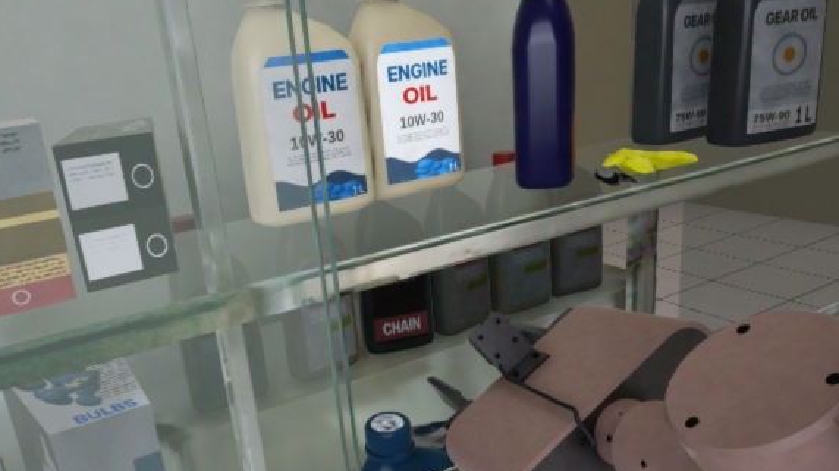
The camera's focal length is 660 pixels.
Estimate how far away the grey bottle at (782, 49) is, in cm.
70.8
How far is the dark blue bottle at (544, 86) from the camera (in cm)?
60.9
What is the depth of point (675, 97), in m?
0.796
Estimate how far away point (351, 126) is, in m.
0.642
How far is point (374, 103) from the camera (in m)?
0.669
